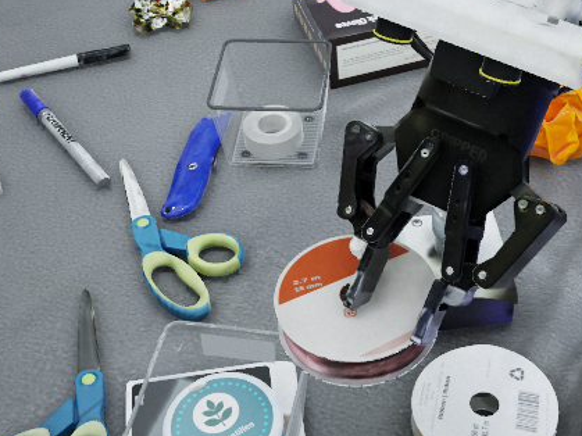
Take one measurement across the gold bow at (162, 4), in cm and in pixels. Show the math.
Real size: about 6.4 cm
Edge pixels: (127, 10), (187, 1)
Size in the image = sqrt((187 - 127)^2 + (10 - 1)^2) = 61 px
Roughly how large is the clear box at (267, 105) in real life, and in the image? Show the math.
Real size: about 11.7 cm
Edge pixels: (264, 166), (271, 38)
Size in the image = sqrt((271 - 264)^2 + (166 - 38)^2) = 128 px
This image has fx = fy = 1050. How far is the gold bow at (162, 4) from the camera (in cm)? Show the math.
Depth = focal length * real size / size in the image = 1050 * 6.4 / 61 = 110.2 cm
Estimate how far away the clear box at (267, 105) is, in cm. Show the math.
Depth = focal length * real size / size in the image = 1050 * 11.7 / 128 = 96.0 cm
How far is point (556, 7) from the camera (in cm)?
55.2
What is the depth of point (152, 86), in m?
1.041
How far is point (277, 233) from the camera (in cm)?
88.0
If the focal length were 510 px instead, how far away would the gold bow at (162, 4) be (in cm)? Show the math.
Depth = focal length * real size / size in the image = 510 * 6.4 / 61 = 53.5 cm
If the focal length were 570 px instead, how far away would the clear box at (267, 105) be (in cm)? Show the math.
Depth = focal length * real size / size in the image = 570 * 11.7 / 128 = 52.1 cm
